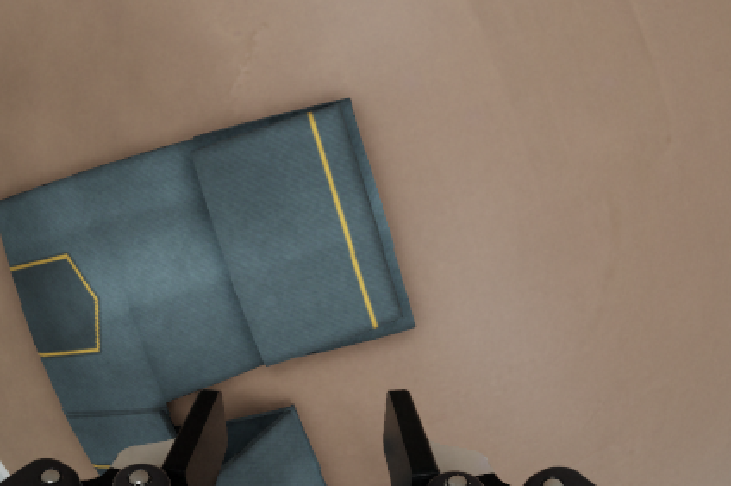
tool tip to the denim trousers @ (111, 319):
0.16 metres
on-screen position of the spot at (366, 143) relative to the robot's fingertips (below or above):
Above
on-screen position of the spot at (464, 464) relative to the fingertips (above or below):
Below
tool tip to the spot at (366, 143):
0.15 metres
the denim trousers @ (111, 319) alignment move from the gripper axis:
0.12 metres to the left, 0.02 metres down
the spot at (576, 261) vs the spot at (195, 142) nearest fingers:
The spot at (195, 142)
